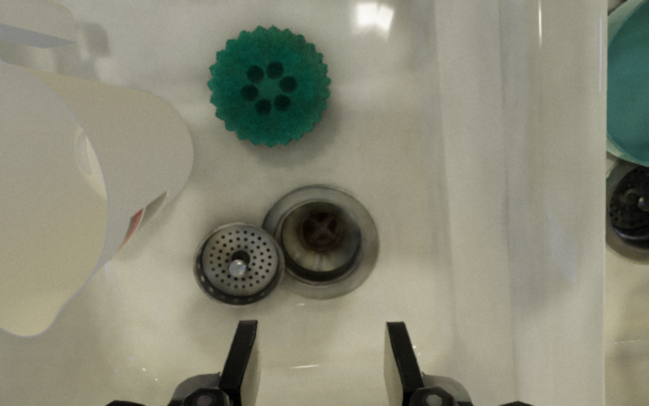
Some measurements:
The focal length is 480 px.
Need depth of the sink strainer at pixel <232, 263> from the camera.
A. 430 mm
B. 249 mm
C. 145 mm
D. 84 mm
A.
Need depth of the green scrubber at pixel <253, 92> from the camera.
A. 1847 mm
B. 401 mm
C. 861 mm
D. 3963 mm
B.
Need depth of the point at <302, 359> from the camera.
A. 485 mm
B. 249 mm
A.
Need depth of the point at <593, 338> from the camera.
A. 293 mm
B. 594 mm
C. 1204 mm
A.
Need depth of the point at <460, 255> from the camera.
A. 135 mm
B. 234 mm
C. 406 mm
C.
Need depth of the point at <312, 254> from the camera.
A. 507 mm
B. 168 mm
C. 882 mm
D. 291 mm
A.
